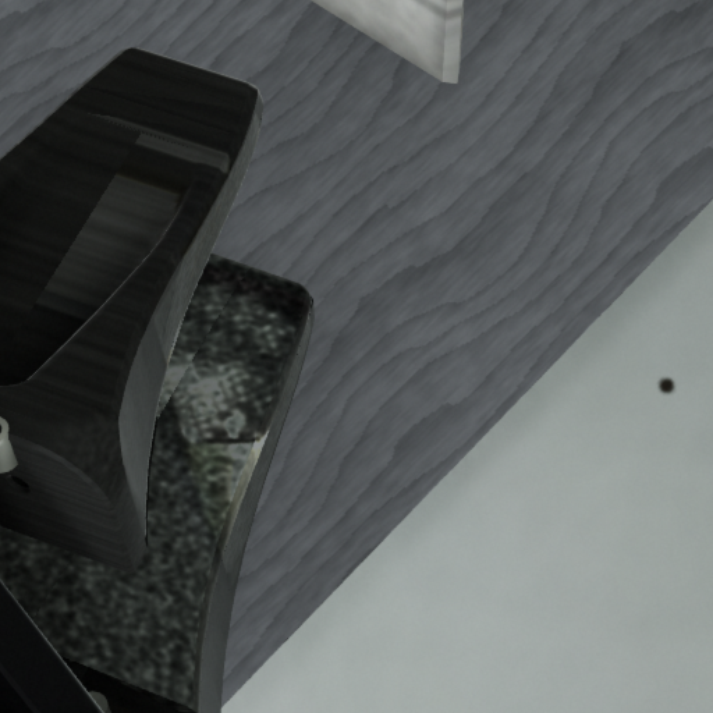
which of the spot at pixel (297, 709) and the spot at pixel (112, 262) does the camera see from farther away spot at pixel (297, 709)
Judging from the image, how far is the spot at pixel (389, 368) from the spot at pixel (60, 243) in cm? Leave out the unit. 17.0
What's the 3D distance the spot at pixel (318, 375) to the spot at pixel (167, 61) in cm? Leave out the unit. 15.3
How far is the spot at pixel (60, 243) from me, looking through this camera in cm? Leave out the unit. 46.8
Could you estimate how far the spot at pixel (389, 368) is from the camera in cm? Leave out the unit. 63.1
How long would a straight line from the spot at pixel (297, 709) to the spot at pixel (213, 444) be in cm? Leave out the unit. 20.6
From where the camera stands, is the spot at pixel (167, 61) or the spot at pixel (318, 375) closer? spot at pixel (167, 61)
What's the distance to the spot at pixel (213, 444) from the camera position in cm? Leave out the unit. 50.4
